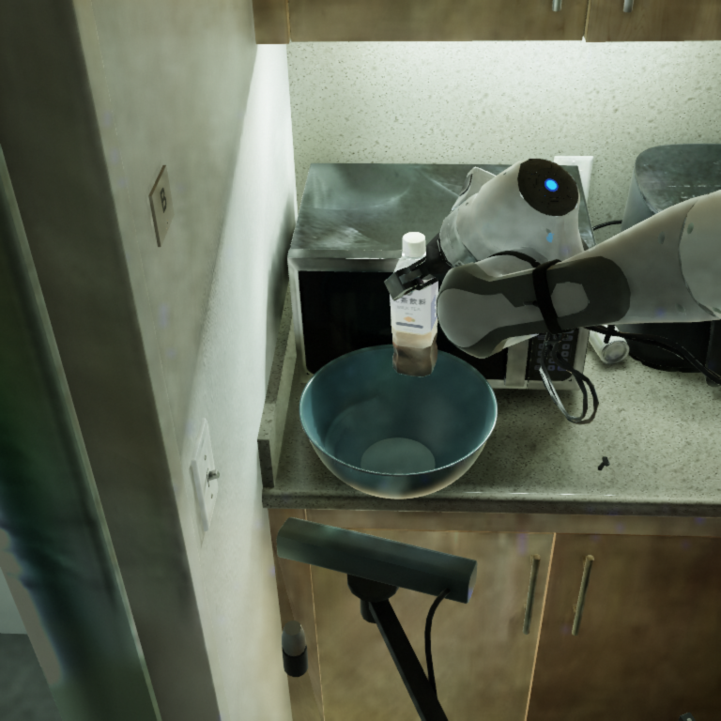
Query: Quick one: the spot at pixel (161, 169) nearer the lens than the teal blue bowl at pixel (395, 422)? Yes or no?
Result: yes
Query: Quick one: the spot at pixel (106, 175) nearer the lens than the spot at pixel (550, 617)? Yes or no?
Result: yes
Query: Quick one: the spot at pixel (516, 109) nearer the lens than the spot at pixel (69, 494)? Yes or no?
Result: no
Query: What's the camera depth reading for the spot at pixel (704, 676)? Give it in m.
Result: about 1.73 m
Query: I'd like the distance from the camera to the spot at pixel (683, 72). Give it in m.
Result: about 1.60 m
